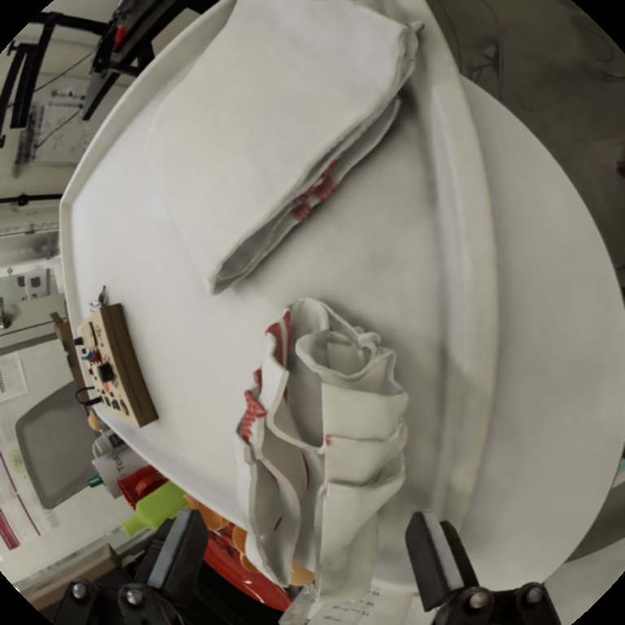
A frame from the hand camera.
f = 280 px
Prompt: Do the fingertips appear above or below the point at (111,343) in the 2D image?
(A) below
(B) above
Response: A

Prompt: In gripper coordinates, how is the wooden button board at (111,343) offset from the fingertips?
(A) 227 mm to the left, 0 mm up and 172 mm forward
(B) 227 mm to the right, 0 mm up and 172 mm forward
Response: A

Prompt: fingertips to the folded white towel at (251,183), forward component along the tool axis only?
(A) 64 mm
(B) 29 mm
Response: A

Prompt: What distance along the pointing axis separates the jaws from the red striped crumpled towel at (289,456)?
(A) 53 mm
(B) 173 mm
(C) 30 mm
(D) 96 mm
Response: C

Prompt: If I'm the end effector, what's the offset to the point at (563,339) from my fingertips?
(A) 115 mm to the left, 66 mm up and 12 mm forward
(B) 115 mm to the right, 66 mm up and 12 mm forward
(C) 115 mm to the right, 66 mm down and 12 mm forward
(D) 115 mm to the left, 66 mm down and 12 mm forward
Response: B

